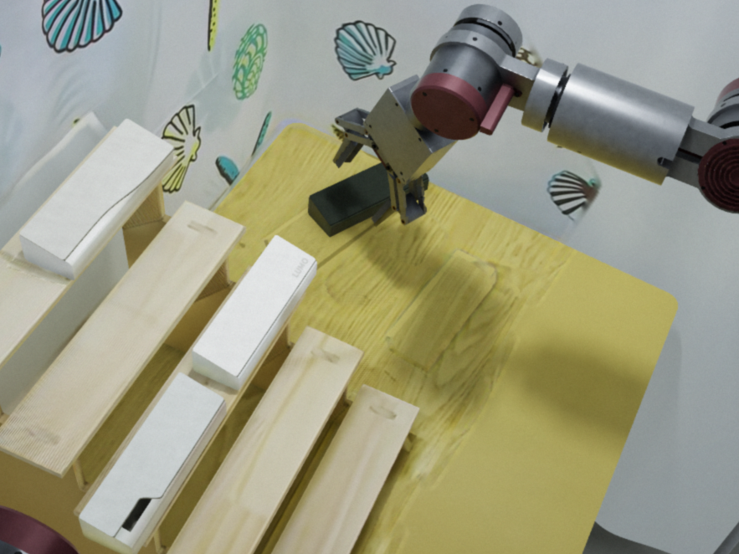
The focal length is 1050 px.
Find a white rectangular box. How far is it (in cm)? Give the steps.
Location: (98, 187)
Endpoints: (70, 177), (122, 222)
Apparent size = √((122 - 70)² + (222 - 177)²) = 69 px
True size ≈ 5.8 cm
Distance from the camera = focal length × true size / apparent size = 1050 × 5.8 / 69 = 88.3 cm
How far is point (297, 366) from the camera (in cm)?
106.3
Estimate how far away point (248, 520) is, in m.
0.95
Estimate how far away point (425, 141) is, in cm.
105.8
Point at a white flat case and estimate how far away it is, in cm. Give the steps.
Location: (135, 488)
Endpoints: (101, 544), (203, 385)
Apparent size = √((203 - 101)² + (544 - 385)²) = 189 px
True size ≈ 15.8 cm
Distance from the camera = focal length × true size / apparent size = 1050 × 15.8 / 189 = 87.8 cm
